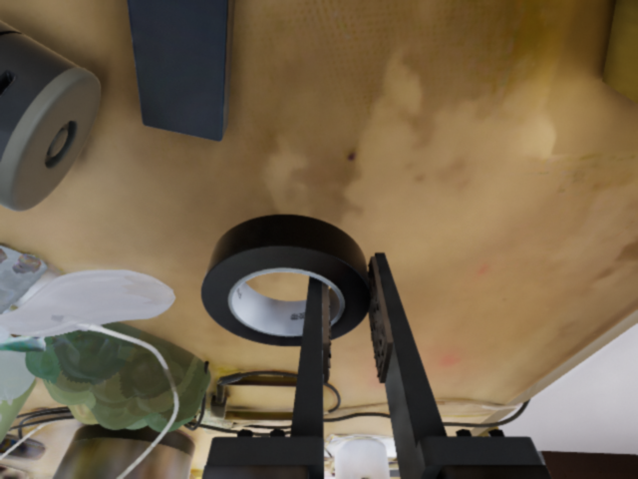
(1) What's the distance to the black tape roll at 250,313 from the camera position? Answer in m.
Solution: 0.154 metres
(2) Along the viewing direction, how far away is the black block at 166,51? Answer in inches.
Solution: 4.5 inches
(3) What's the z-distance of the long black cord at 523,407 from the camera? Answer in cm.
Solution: 36.3 centimetres
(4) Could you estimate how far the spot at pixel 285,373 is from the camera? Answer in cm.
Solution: 31.3 centimetres
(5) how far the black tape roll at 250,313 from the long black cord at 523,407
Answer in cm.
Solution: 35.7 centimetres
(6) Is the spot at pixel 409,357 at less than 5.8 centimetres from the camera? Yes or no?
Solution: no
